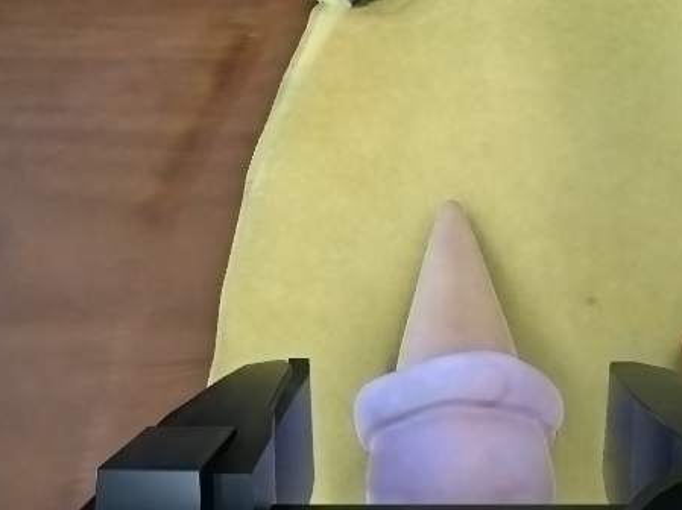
Is the separation between the spot at 480,59 and the tool tip below 70 millimeters?
[a] No [b] Yes
=> a
I need to point straight at the spot at 664,47. How much left/right, how much up/down?
[a] 61 millimeters left, 82 millimeters up [b] 61 millimeters left, 82 millimeters down [c] 61 millimeters right, 82 millimeters up [d] 61 millimeters right, 82 millimeters down
=> c
Looking down the gripper's axis, how far ahead of the tips is the spot at 14,386?
[a] 36 millimeters [b] 9 millimeters [c] 18 millimeters [d] 4 millimeters
=> a
Should the TCP slide left or right to align with the spot at 14,386?
[a] right [b] left
=> b
tcp to the spot at 664,47 along the approach axis, how far
[a] 168 millimeters [b] 655 millimeters [c] 332 millimeters [d] 85 millimeters
=> d
